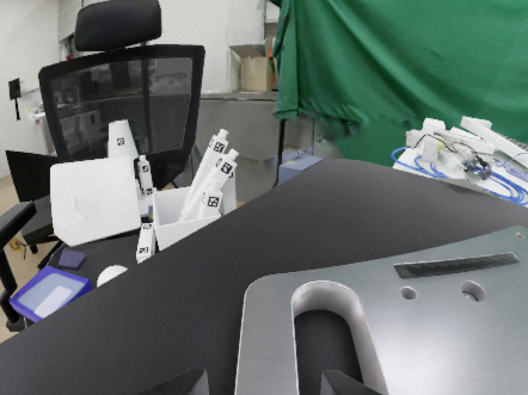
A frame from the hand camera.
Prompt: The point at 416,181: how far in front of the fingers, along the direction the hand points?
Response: 21.7 centimetres ahead.

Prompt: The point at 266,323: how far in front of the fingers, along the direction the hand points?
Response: 3.0 centimetres ahead.

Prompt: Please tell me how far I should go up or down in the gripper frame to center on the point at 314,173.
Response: Go 10.5 centimetres up.

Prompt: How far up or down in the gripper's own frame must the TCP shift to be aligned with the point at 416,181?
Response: Move 9.5 centimetres up.

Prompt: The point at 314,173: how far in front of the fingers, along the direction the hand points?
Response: 22.9 centimetres ahead.

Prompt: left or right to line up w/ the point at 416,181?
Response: From what I can see, right.

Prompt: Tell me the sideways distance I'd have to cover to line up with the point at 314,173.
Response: Should be 5.1 centimetres right.

